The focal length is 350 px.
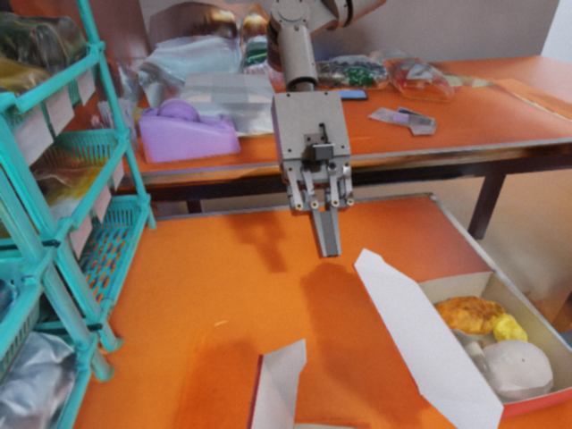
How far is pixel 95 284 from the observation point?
56.2 cm

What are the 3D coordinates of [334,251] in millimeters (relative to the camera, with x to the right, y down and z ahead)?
(59, 45, 422)

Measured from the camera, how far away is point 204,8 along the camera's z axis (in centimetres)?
112.1

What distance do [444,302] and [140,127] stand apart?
608 millimetres

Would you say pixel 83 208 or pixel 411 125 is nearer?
pixel 83 208

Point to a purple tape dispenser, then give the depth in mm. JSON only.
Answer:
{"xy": [169, 142], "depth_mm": 699}

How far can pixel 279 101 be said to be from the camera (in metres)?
0.455

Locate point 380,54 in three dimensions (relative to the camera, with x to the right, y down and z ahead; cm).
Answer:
(33.6, -57.1, 124.7)

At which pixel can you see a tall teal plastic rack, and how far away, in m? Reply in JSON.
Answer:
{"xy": [79, 80], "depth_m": 0.461}

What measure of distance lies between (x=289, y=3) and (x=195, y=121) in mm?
307

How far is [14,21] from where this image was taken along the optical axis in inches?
16.42

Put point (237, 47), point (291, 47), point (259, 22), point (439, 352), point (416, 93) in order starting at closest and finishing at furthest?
1. point (439, 352)
2. point (291, 47)
3. point (416, 93)
4. point (237, 47)
5. point (259, 22)

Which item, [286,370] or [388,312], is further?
[388,312]

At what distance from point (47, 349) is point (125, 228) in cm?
34.0

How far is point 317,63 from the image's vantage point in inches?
42.52

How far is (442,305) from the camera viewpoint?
480 millimetres

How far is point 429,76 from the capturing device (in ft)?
3.187

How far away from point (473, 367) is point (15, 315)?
43.8 cm

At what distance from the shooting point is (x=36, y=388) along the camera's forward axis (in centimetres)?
33.1
